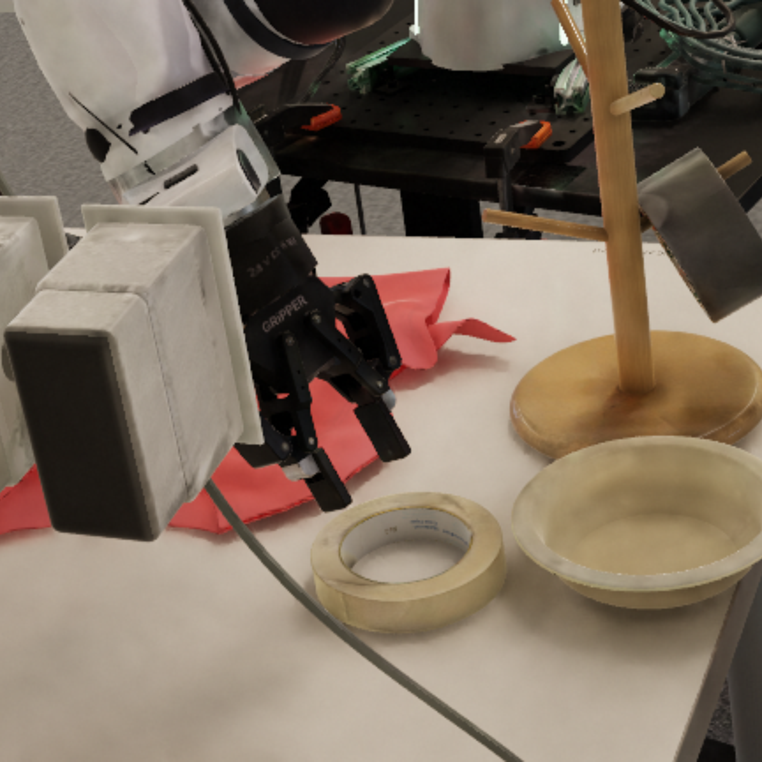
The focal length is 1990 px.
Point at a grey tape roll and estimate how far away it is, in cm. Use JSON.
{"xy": [718, 256], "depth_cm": 123.2}
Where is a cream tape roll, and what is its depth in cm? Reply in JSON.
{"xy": [485, 563], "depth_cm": 116.7}
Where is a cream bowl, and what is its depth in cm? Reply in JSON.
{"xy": [602, 535], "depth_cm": 120.8}
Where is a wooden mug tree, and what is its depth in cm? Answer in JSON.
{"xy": [586, 388], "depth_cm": 133.5}
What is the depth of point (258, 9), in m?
1.096
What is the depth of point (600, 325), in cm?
143.4
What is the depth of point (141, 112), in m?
1.078
